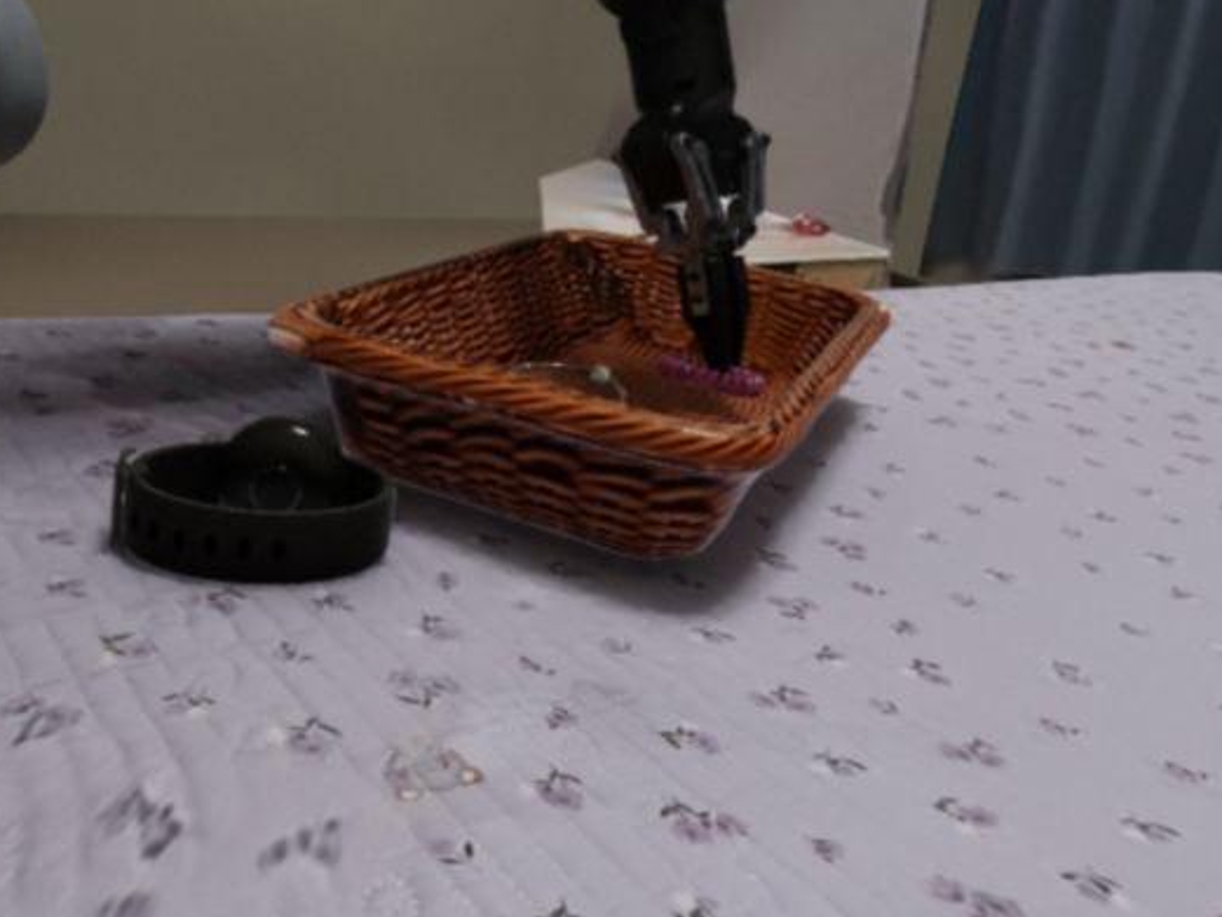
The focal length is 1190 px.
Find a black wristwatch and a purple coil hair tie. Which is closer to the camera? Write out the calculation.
Black wristwatch: pixel (280, 505), depth ≈ 39.7 cm
Purple coil hair tie: pixel (671, 364), depth ≈ 55.1 cm
Depths: 39.7 < 55.1
Answer: black wristwatch
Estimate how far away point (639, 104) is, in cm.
55.7
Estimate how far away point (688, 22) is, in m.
0.54
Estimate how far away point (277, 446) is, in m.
0.39
